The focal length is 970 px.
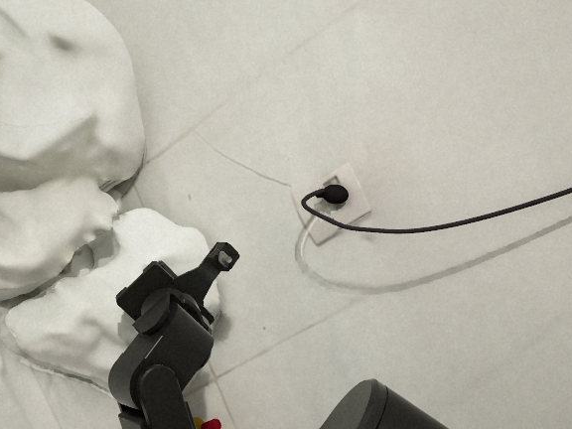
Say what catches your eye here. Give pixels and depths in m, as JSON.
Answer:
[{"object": "wall socket", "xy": [361, 205], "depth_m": 1.147}]

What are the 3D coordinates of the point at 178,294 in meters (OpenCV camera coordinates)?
(-0.121, 0.090, 1.088)

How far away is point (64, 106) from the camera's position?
117.1 cm

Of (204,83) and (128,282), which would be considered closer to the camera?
(128,282)

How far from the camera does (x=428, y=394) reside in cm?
111.4

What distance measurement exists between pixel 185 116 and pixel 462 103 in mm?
402

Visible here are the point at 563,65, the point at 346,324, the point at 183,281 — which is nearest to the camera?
the point at 563,65

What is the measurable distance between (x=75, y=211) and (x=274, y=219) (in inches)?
9.77

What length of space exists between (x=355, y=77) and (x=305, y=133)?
0.096m

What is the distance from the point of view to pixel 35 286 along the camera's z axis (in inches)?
46.62

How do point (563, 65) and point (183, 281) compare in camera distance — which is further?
point (183, 281)

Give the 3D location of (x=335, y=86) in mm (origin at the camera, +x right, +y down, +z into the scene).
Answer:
(59, -154, 1167)

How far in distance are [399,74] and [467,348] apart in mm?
321

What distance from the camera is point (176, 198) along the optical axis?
1317 mm

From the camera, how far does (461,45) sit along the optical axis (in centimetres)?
107.2

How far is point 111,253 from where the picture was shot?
128.0 centimetres

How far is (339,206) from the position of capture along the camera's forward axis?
1165 millimetres

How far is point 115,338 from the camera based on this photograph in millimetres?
1172
